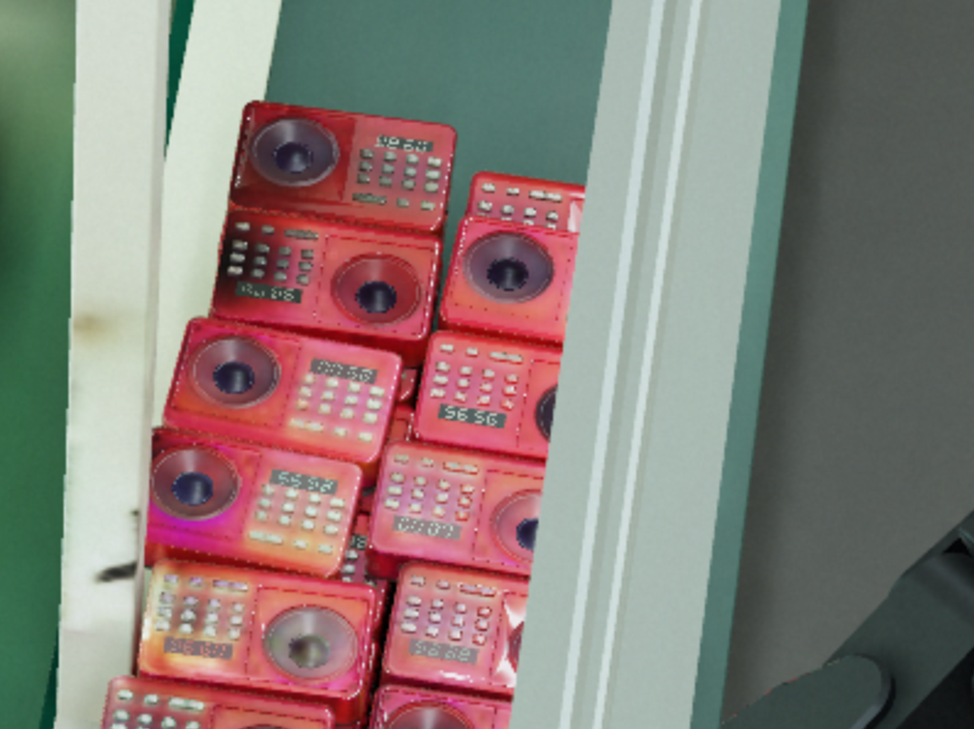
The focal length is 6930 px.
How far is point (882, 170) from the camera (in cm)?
469.1
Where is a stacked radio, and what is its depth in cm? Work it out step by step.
Pixel: (299, 647)
Edges: (144, 624), (371, 657)
Size in pixels = sqrt((371 - 144)^2 + (657 - 624)^2) = 229 px
Physical size ≈ 11.3 cm
Depth = focal length * physical size / size in pixels = 6930 * 11.3 / 229 = 342.0 cm
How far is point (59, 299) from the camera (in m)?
3.719
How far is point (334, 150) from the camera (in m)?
3.608
